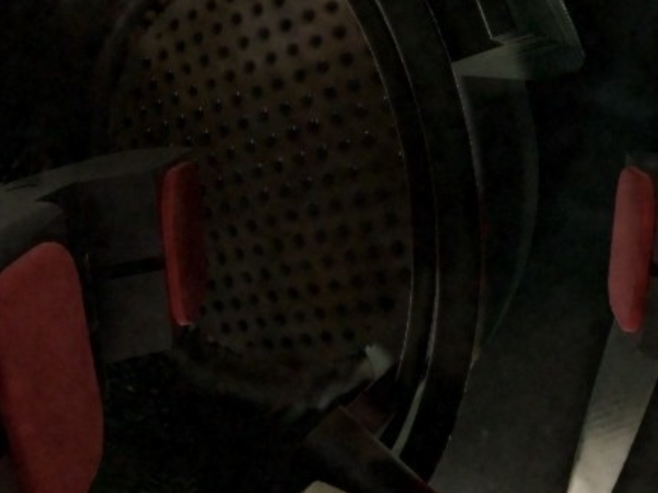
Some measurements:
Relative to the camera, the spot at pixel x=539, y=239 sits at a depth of 21.9 cm.
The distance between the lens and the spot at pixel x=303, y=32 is 22.6 cm.
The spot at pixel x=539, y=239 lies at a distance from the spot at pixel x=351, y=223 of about 6.4 cm.
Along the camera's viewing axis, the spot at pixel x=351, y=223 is 23.5 cm out.
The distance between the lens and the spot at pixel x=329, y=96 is 22.9 cm.
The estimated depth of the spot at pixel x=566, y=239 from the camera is 21.4 cm.
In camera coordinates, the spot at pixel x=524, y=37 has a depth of 9.8 cm.
